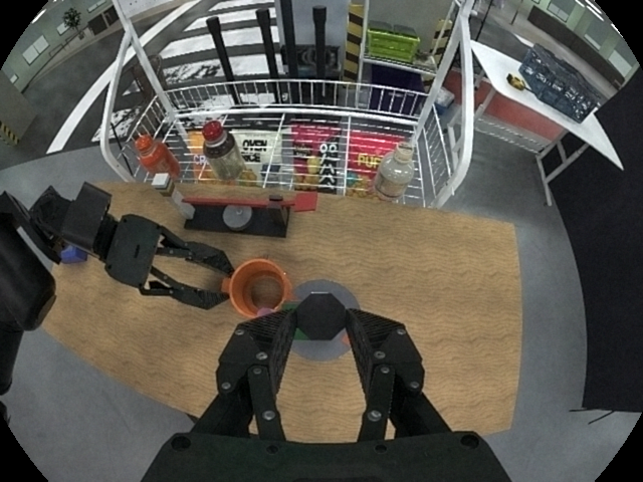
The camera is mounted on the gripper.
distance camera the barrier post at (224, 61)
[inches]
Its depth is about 47.8 inches.
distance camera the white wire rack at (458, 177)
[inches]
Its depth is about 13.7 inches.
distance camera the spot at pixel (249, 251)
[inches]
Its depth is about 14.4 inches.
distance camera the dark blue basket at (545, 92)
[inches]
Its depth is about 30.3 inches.
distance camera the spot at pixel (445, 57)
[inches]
Its depth is about 14.0 inches.
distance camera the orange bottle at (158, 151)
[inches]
Its depth is about 16.1 inches.
